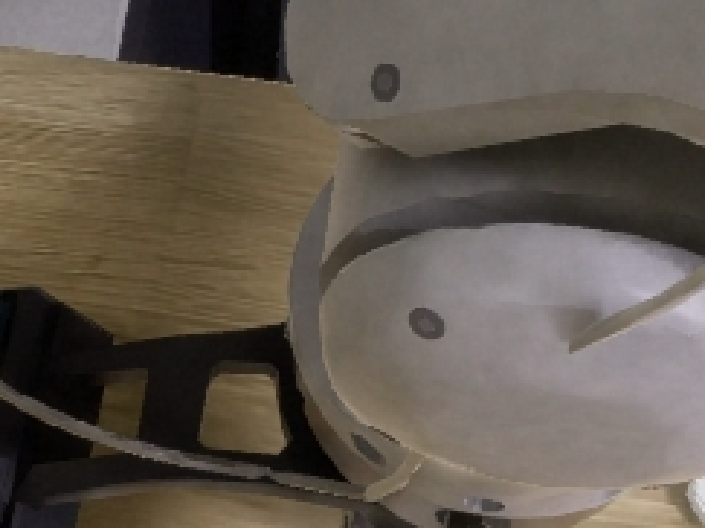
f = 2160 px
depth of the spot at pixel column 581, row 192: 297 mm
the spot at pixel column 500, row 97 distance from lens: 283 mm
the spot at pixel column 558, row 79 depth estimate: 276 mm
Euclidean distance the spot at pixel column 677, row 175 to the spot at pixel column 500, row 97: 32 mm
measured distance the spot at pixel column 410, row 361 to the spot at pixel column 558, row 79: 53 mm
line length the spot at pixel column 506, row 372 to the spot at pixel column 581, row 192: 27 mm
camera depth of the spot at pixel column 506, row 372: 303 mm
